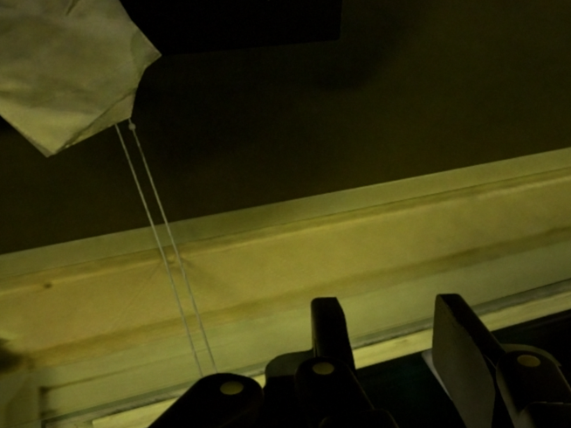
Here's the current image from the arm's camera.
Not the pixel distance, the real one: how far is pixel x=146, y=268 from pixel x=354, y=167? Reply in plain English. From pixel x=146, y=268 to pixel x=354, y=167 it is 26 centimeters.
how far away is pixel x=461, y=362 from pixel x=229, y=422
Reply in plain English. As the crow flies, pixel x=229, y=422 to pixel x=461, y=362 is 6 centimeters.
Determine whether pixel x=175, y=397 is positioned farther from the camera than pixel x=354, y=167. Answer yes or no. no
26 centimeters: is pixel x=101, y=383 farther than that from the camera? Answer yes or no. yes
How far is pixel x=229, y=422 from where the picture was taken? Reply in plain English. From where the picture was taken, pixel x=229, y=422 is about 11 centimeters away.
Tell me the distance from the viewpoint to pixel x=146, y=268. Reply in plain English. The depth of pixel x=146, y=268 is 42 centimeters.
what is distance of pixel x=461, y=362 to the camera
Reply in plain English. In this image, the depth of pixel x=461, y=362 is roughly 14 centimeters.
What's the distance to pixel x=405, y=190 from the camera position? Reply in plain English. In camera coordinates, pixel x=405, y=190 has a depth of 54 centimeters.
